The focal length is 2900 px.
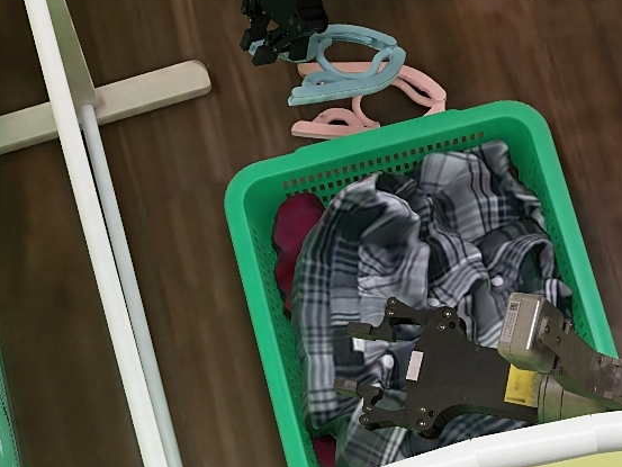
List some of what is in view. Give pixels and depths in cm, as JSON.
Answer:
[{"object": "blue folding hanger", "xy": [304, 93], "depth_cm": 226.5}, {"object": "clothing rack", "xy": [59, 73], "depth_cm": 200.1}]

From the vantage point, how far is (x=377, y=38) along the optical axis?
7.697ft

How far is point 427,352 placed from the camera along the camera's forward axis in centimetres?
201.1

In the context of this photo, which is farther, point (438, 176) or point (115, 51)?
point (115, 51)

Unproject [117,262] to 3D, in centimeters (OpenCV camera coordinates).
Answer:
(-16.2, 2.4, 241.9)

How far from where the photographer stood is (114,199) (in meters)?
2.440

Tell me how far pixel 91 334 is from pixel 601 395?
634mm

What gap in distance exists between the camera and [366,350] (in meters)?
2.261

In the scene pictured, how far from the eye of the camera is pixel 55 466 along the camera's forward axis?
7.814 ft

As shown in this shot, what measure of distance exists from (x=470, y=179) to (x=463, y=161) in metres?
0.016

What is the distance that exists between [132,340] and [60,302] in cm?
52.2

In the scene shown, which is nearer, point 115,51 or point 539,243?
point 539,243

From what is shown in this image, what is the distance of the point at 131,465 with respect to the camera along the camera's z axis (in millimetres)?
2377

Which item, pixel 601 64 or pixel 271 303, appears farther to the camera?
pixel 601 64

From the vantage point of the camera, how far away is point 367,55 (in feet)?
8.204

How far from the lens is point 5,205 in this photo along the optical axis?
2.475 m

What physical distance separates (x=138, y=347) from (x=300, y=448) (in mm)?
203

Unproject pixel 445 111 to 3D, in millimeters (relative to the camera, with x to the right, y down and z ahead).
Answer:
(109, -98, 2353)
